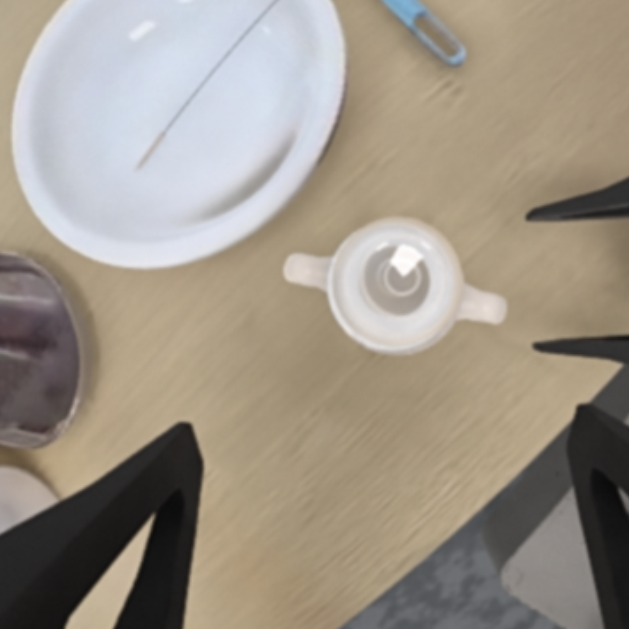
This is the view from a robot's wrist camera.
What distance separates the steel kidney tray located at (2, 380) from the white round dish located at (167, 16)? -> approximately 0.266 meters
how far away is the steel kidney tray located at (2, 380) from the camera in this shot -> approximately 0.330 meters
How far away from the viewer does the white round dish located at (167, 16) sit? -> approximately 0.299 meters
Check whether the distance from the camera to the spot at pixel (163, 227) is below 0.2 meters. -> nope
